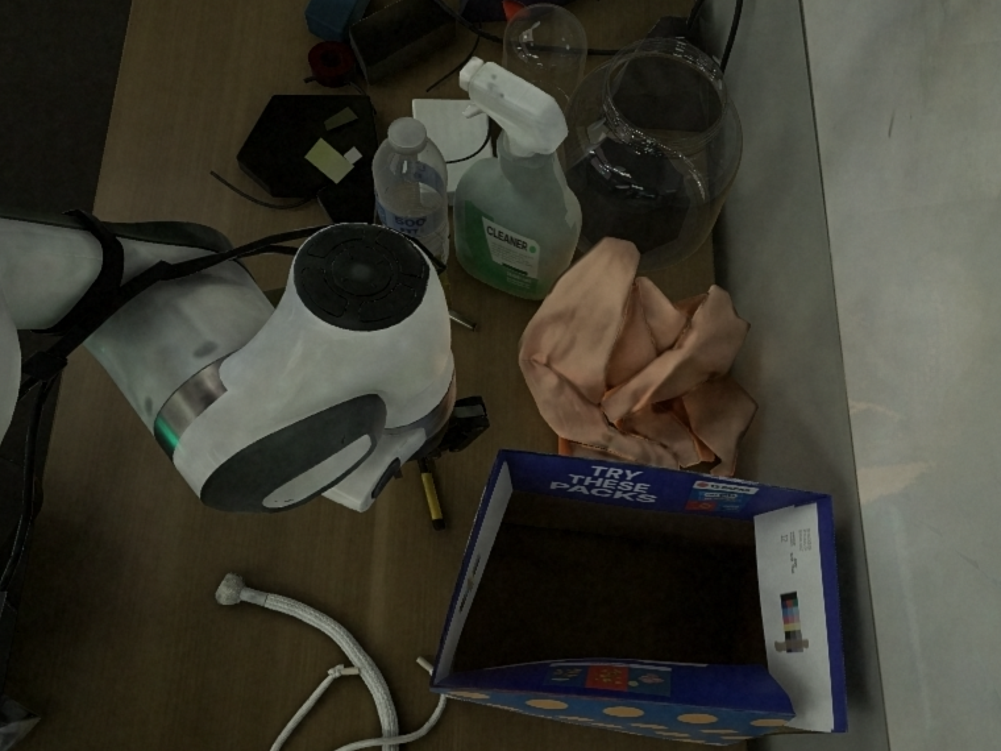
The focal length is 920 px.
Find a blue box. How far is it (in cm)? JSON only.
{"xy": [731, 560], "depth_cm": 85.5}
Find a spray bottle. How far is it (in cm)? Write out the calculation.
Pixel: (506, 222)
Edges: (455, 190), (577, 240)
Size in the image = sqrt((577 - 455)**2 + (240 - 190)**2) = 132 px
Physical size ~ 11.9 cm
Distance = focal length * physical size / size in the image = 920 * 11.9 / 132 = 82.9 cm
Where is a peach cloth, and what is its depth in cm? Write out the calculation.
Pixel: (590, 312)
Edges: (534, 314), (750, 423)
Size in the image = sqrt((750 - 534)**2 + (423 - 314)**2) = 242 px
Physical size ~ 22.8 cm
Distance = focal length * physical size / size in the image = 920 * 22.8 / 242 = 86.7 cm
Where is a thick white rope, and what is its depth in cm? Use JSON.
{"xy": [386, 713], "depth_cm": 76.2}
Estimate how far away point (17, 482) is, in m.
0.705
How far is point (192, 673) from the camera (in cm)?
76.5
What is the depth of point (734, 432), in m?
0.867
